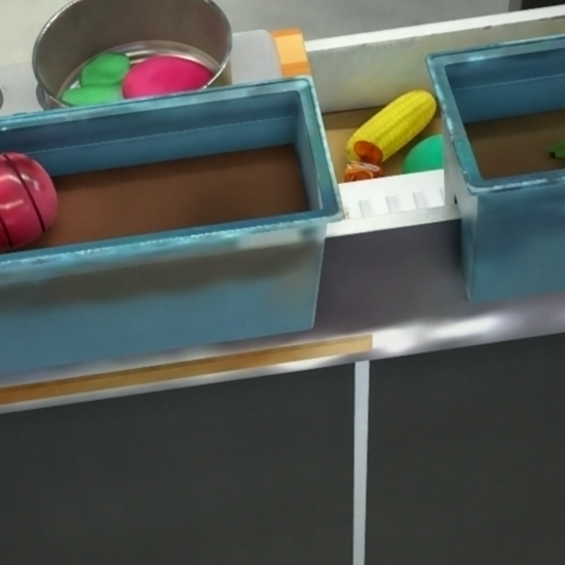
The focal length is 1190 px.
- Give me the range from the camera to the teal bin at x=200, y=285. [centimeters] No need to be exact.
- 62 cm.
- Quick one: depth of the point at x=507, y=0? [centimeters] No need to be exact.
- The camera is 178 cm from the point at x=507, y=0.
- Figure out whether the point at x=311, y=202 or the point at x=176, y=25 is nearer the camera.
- The point at x=311, y=202 is the nearer one.
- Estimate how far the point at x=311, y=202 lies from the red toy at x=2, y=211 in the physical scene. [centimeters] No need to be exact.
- Best guess: 16 cm.
